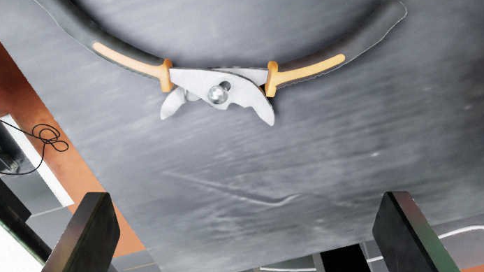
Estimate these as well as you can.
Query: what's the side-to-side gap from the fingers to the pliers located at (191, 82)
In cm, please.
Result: 3.1 cm to the left
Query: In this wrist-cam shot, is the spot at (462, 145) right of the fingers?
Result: yep
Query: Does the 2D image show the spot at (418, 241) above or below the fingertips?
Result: below
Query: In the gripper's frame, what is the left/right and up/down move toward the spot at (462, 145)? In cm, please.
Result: 15.8 cm to the right, 5.0 cm down
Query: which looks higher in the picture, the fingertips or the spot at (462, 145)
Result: the spot at (462, 145)
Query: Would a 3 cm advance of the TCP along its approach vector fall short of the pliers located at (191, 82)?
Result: yep
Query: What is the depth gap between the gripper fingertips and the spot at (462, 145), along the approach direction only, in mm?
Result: 84 mm
